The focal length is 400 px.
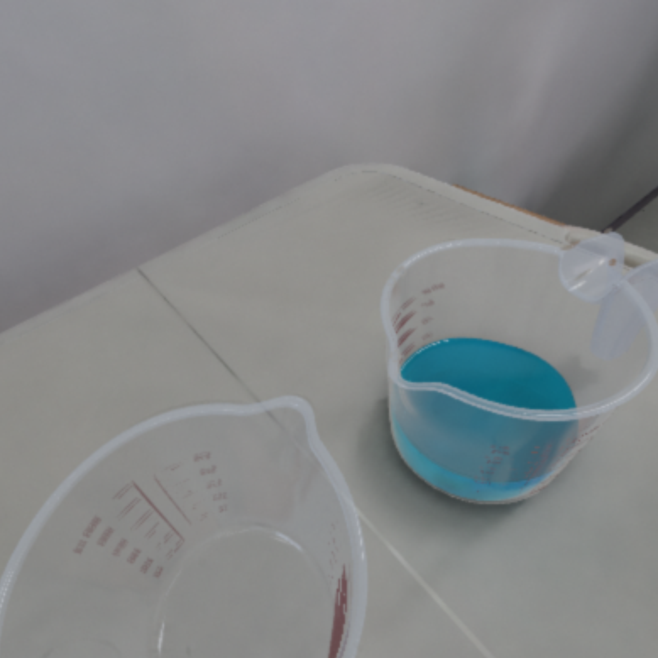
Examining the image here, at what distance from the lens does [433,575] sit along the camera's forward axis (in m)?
0.164

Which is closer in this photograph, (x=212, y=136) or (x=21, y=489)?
(x=21, y=489)

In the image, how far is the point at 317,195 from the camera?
0.396 meters

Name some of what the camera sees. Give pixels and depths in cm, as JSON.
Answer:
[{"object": "beaker", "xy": [548, 320], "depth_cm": 18.8}]

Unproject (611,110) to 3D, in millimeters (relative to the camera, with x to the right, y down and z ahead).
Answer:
(780, -604, 1225)

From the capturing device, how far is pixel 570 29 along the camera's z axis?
0.875m

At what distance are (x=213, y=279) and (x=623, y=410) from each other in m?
0.271

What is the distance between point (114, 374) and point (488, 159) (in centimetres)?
91.3

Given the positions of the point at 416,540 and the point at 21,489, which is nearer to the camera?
the point at 416,540

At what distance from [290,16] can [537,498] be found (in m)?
0.537

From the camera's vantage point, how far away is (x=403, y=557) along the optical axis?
169 mm

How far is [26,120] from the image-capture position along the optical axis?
1.168 feet

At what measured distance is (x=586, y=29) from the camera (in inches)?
35.95

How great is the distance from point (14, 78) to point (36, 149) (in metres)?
0.056

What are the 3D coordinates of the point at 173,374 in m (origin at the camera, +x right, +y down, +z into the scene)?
(-0.099, 0.029, 0.247)

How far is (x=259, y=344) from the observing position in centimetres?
26.2

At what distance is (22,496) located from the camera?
0.637ft

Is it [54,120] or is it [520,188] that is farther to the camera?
[520,188]
